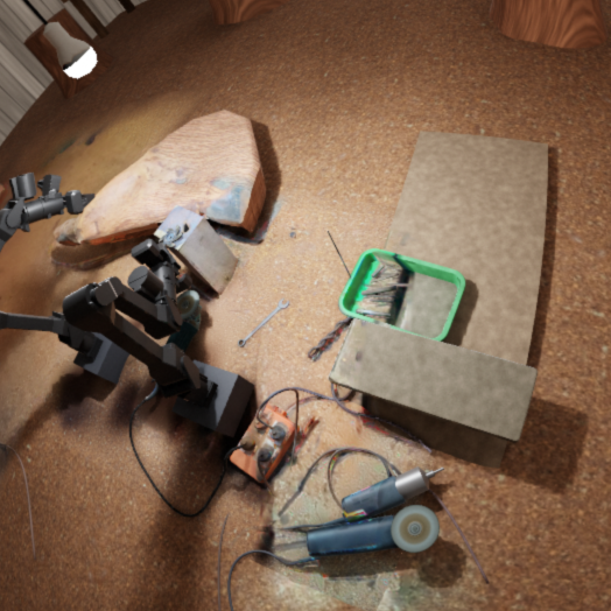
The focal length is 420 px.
**How much distance separates the camera from the large wooden log at [220, 182]? Tell me briefly.**
Maybe 114.9 cm.

**Has the green shallow plastic container at [420, 297] got more than 140 cm of space between it and the camera? Answer yes or no.**
no

**Is the blue angle grinder at [422, 527] further back in the scene than the upright rectangular block at [197, 253]? Answer yes or no.**
no

**How far is the grey board at [390, 377] from me, looking through this camera? Answer in a sentence.**
It's roughly 79.4 cm from the lens.

**Depth check: is pixel [166, 183] in front of pixel [498, 208] from the camera's point of view? Answer yes or no.**
no

